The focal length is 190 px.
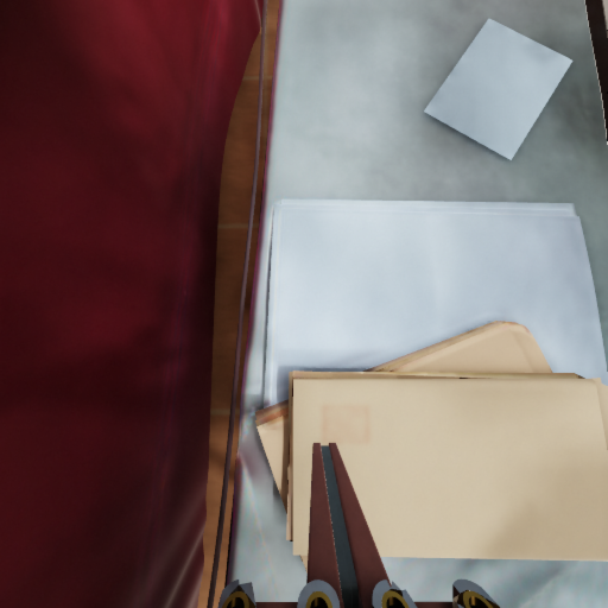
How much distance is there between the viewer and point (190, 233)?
1.659ft

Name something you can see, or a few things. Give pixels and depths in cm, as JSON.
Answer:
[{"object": "tan envelope", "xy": [424, 373], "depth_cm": 15.7}, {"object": "large paper sheet", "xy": [271, 355], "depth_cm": 17.5}]

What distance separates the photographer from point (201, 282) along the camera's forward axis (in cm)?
54.7

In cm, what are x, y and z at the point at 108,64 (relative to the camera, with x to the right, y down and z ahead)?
(-32.0, -39.2, 31.4)

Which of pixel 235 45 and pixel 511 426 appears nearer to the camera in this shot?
pixel 511 426

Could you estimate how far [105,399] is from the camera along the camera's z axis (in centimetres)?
28.0

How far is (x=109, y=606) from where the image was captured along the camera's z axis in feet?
0.900

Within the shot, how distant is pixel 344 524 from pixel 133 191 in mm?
491

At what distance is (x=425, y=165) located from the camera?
8.03 inches

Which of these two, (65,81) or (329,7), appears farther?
(65,81)

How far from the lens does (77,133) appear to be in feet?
0.854

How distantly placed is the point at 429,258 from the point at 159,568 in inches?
27.89

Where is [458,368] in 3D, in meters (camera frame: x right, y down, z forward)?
(0.131, 0.055, 0.162)

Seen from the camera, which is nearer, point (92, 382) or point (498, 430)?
point (498, 430)

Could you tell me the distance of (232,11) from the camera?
0.612m

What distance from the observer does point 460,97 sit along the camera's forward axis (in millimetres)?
211

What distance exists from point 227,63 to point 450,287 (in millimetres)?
993

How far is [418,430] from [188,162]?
2.341 ft
